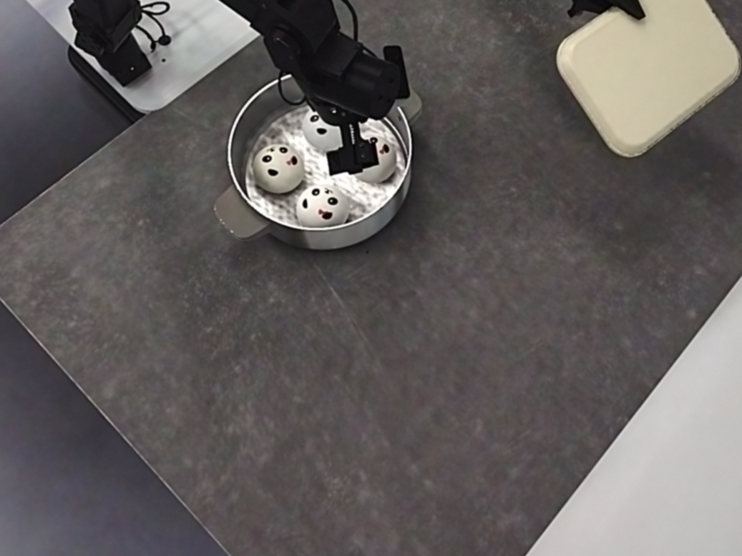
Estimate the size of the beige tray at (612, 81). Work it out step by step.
Actual size: about 17.0 cm
Edges: (612, 7), (687, 117)
Apparent size = sqrt((687 - 612)^2 + (117 - 7)^2) = 133 px
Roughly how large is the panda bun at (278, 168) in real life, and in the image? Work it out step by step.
Actual size: about 6.9 cm
Edges: (252, 168), (304, 168)
Apparent size = 304 - 252 = 52 px
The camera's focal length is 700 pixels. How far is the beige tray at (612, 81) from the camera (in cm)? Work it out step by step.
Depth = focal length * actual size / apparent size = 700 * 17.0 / 133 = 89.5 cm
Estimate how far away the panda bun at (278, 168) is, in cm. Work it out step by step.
Depth = focal length * actual size / apparent size = 700 * 6.9 / 52 = 92.9 cm
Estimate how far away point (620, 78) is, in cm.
86.7
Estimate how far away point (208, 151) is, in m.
1.002
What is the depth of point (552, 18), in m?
1.132
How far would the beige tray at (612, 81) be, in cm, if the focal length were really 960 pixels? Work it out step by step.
Depth = focal length * actual size / apparent size = 960 * 17.0 / 133 = 122.7 cm
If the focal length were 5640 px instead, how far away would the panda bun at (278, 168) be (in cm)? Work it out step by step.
Depth = focal length * actual size / apparent size = 5640 * 6.9 / 52 = 748.4 cm
